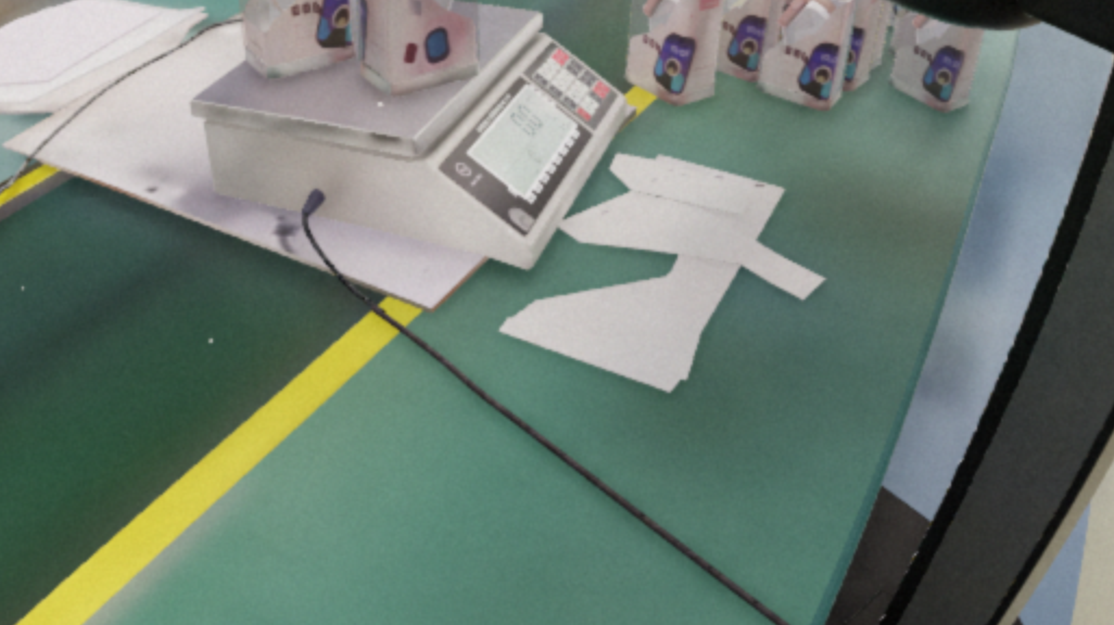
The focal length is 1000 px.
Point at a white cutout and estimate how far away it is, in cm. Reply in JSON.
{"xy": [615, 220], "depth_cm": 85.2}
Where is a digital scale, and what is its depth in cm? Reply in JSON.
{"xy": [550, 118], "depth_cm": 88.6}
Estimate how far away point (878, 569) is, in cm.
110.6
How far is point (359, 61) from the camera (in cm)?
86.9
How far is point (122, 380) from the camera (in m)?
0.71
